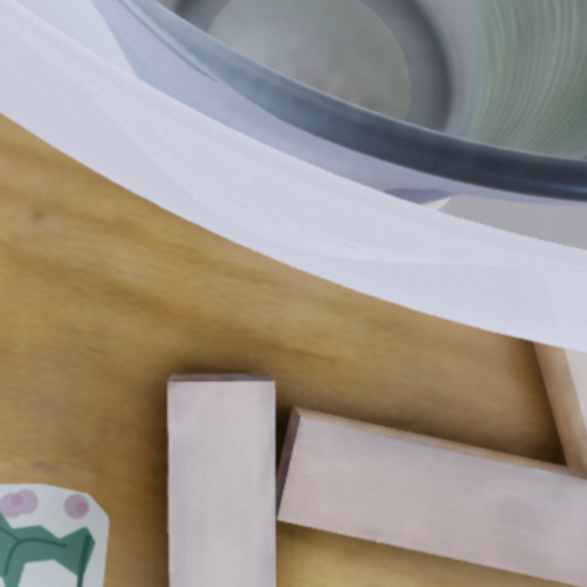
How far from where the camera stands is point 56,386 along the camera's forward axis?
0.519ft

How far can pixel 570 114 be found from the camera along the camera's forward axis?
11.1 cm

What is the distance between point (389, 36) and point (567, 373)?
88 millimetres

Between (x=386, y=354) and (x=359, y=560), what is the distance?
0.169ft

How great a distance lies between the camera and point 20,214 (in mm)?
158

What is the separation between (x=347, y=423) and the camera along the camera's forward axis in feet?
0.513

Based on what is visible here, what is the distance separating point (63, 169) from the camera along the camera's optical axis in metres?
0.159

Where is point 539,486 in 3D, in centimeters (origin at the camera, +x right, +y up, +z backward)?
(5.5, -4.4, -15.6)

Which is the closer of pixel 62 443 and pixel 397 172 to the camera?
pixel 397 172

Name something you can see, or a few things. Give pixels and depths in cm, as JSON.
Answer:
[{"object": "light wooden block", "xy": [207, 509], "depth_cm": 14.8}]

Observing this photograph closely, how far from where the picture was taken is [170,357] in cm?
16.2

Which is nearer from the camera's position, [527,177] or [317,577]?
[527,177]

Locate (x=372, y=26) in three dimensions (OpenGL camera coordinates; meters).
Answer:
(0.018, 0.063, -0.164)

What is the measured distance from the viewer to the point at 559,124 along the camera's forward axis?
11.2cm

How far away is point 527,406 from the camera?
17.2cm

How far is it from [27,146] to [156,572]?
0.109m

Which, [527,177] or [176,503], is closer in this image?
[527,177]
